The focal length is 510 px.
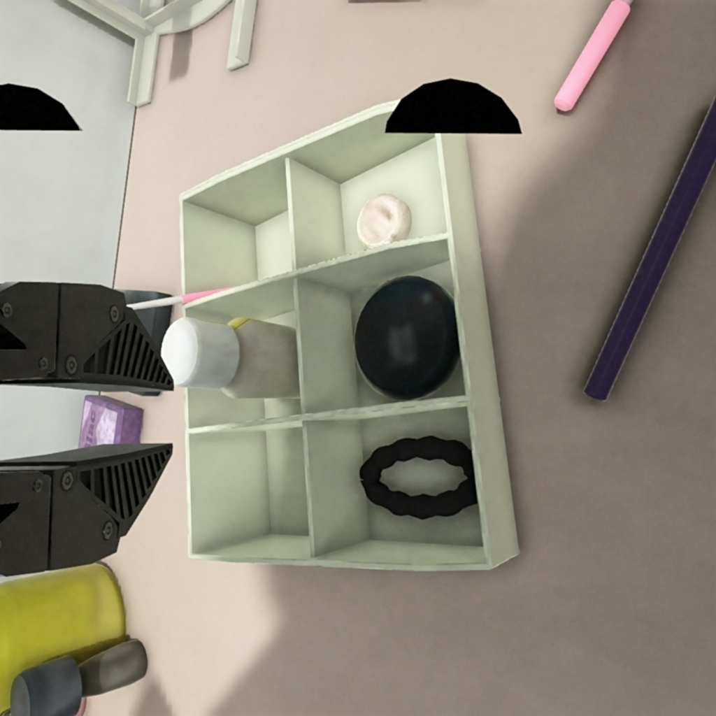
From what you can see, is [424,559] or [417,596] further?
[417,596]

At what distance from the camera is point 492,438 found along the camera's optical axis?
0.768 ft

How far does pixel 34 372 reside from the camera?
0.117 meters

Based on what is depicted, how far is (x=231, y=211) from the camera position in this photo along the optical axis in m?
0.345

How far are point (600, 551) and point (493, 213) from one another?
163 mm

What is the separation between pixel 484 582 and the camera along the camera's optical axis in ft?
0.808

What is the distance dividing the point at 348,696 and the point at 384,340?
203 millimetres

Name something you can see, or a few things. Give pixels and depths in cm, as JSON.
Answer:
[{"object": "flat pink brush", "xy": [622, 8], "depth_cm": 21.9}, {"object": "black hair tie", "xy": [389, 458], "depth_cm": 26.9}]

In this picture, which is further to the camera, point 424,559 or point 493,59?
point 493,59

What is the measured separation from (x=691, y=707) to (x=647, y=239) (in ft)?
0.593

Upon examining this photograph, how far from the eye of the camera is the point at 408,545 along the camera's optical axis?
0.857 feet

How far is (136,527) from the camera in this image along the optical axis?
448mm

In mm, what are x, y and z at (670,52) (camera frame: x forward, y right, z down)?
(213, 130, -127)

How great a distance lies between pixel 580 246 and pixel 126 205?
0.442 m

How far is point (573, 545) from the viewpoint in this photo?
22.2 centimetres

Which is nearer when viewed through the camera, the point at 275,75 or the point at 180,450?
the point at 275,75

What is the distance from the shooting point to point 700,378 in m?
0.198

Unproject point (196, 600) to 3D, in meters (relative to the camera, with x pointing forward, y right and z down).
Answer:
(0.387, -0.122, 0.183)
